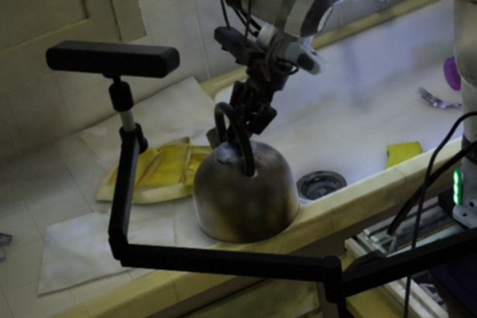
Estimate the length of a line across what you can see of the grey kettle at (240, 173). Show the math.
True size ≈ 25.7 cm
Endpoints: (226, 102), (255, 242)
Apparent size = √((255 - 226)² + (242 - 102)²) = 143 px
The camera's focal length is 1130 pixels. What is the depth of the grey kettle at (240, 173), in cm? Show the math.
Depth = focal length × true size / apparent size = 1130 × 25.7 / 143 = 203.1 cm
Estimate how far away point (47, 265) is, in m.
2.097
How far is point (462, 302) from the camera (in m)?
1.578
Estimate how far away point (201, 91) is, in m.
2.446
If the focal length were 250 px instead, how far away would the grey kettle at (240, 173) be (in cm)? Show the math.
Depth = focal length × true size / apparent size = 250 × 25.7 / 143 = 44.9 cm
